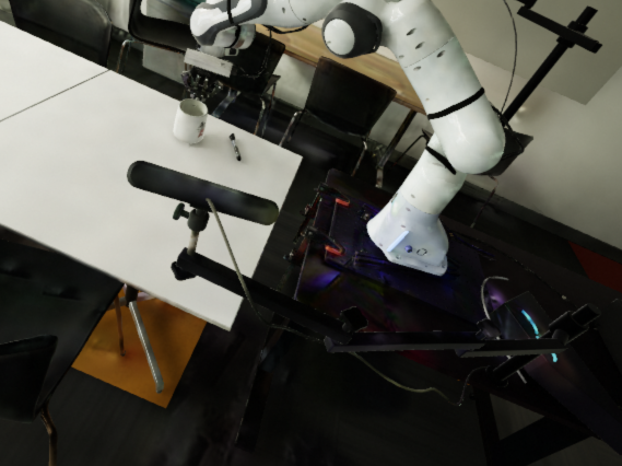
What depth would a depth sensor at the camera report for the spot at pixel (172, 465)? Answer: The depth is 4ft.
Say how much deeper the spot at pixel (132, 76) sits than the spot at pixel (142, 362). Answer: The spot at pixel (132, 76) is 4ft farther back.
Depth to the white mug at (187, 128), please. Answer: The camera is 4ft from the white mug at (187, 128).
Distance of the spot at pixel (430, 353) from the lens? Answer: Somewhere near 3ft.
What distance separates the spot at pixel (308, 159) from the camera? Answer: Somewhere near 9ft.
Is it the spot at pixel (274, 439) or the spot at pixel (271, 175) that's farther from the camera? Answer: I'd go with the spot at pixel (274, 439).
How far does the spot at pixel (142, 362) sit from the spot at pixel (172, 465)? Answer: 1ft
